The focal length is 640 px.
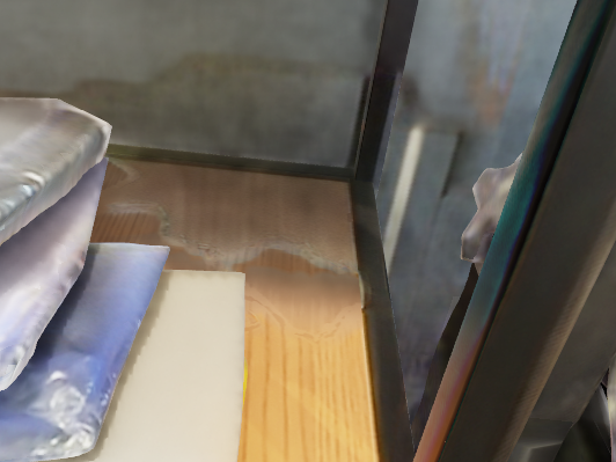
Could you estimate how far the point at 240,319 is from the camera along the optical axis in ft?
0.991

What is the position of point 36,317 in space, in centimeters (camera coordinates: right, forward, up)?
(-8.6, 19.3, -2.7)

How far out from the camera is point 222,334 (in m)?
0.289

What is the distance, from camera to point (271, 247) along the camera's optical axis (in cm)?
43.1

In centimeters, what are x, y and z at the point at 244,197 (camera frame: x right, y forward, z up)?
(-4.9, 48.3, 2.5)

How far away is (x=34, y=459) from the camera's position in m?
0.193

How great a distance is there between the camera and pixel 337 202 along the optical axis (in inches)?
19.44

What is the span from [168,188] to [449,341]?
231mm

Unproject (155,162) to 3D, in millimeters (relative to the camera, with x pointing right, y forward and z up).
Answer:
(-125, 513, 55)

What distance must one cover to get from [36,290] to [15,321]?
21 mm

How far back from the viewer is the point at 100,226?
427 millimetres

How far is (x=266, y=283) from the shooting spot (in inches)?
15.62

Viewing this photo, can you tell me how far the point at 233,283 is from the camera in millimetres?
324

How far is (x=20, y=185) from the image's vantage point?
0.200 meters
